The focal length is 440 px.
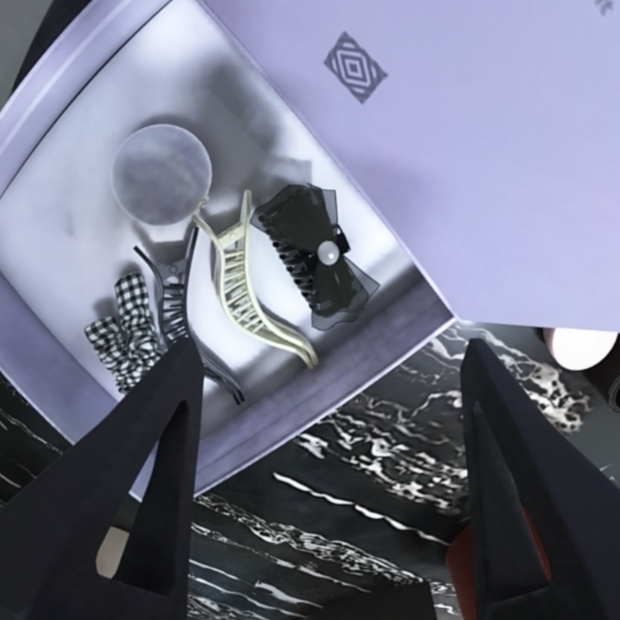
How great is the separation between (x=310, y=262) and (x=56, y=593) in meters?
0.186

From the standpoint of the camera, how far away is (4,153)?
197mm

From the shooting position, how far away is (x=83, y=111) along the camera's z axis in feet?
0.707

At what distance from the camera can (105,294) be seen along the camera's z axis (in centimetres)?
25.9

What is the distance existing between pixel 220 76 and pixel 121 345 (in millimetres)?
161

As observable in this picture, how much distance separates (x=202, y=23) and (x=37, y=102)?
0.098 metres

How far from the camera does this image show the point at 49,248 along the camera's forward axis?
0.248m

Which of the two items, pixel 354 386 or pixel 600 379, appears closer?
pixel 354 386

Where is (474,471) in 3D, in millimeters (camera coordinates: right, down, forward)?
(38, 38, 93)

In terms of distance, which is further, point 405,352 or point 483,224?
point 405,352

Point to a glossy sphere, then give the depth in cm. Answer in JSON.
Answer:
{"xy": [170, 174], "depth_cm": 19.0}

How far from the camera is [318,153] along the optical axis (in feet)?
0.728

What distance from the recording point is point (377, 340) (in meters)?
0.233

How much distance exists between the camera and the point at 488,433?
0.093 metres

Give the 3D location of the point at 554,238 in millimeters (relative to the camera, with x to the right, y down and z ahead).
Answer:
(71, -21, 113)

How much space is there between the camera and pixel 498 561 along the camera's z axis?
3.23 inches

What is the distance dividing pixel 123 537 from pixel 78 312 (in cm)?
21.4

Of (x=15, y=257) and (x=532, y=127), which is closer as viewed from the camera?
(x=532, y=127)

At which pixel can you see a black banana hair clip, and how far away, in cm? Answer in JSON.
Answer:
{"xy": [169, 271], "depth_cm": 22.8}

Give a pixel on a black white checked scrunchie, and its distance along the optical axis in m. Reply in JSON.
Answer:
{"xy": [141, 355], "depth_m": 0.245}

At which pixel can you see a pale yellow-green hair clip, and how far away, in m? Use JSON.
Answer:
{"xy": [286, 339], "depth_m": 0.246}
